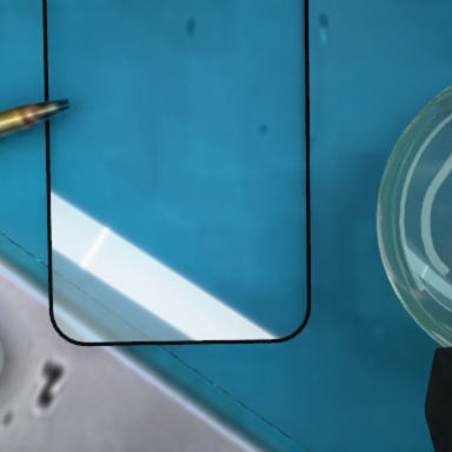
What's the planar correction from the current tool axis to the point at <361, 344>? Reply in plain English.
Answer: It's 5.1cm to the right and 4.5cm down.
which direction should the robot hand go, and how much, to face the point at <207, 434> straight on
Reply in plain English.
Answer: Just 0.8cm to the right and 6.7cm down.
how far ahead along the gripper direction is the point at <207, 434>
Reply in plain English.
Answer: That'd be 5.4cm.
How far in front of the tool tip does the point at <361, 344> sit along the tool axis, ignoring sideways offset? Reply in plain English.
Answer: Approx. 6.4cm.
